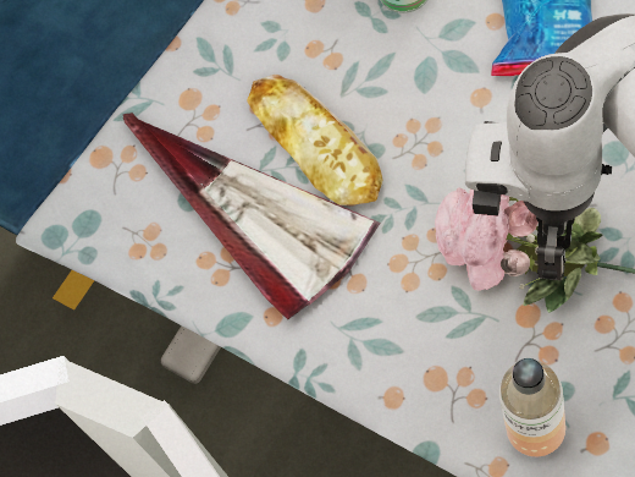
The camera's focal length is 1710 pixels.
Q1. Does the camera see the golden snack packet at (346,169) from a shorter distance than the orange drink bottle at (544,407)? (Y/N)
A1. N

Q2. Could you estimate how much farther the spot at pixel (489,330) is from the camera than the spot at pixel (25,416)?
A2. The spot at pixel (489,330) is 1.01m farther back.

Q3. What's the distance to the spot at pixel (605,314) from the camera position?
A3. About 1.88m from the camera.

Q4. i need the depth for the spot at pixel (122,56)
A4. The camera is 2.08m from the spot at pixel (122,56).

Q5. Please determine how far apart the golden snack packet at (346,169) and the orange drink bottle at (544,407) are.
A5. About 0.42m, straight-line.

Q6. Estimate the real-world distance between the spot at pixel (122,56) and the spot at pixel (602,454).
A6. It comes to 0.75m.

